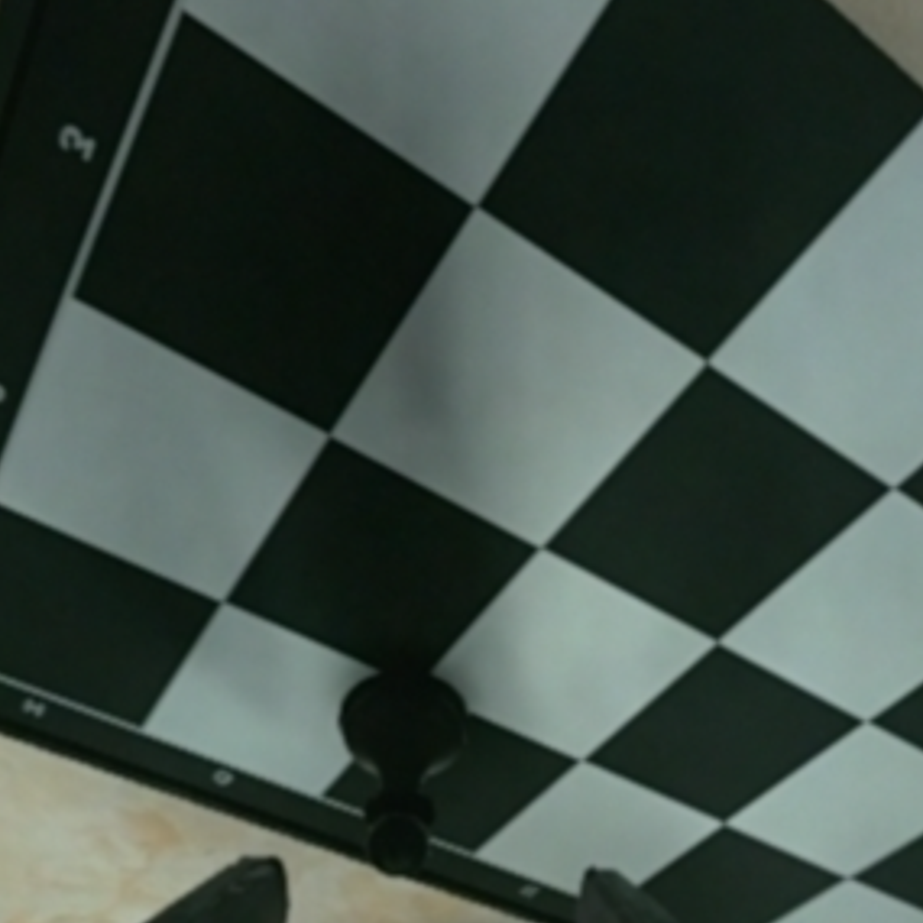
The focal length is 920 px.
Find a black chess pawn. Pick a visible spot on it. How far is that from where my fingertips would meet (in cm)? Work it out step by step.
Where the fingertips would meet: pixel (425, 858), depth ≈ 13.9 cm
Black chess pawn: pixel (425, 717), depth ≈ 15.1 cm
Ahead = object depth - fingertip depth = 15.1 - 13.9 = 1.2 cm
Right of the fingertips ≈ 0.0 cm
Down from the fingertips ≈ -2.0 cm
Distance = √(ahead² + right² + down²) = √(1.2² + 0.0² + (-2.0)²) = 2.3 cm
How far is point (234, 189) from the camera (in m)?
0.104
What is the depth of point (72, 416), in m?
0.123
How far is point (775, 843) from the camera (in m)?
0.187
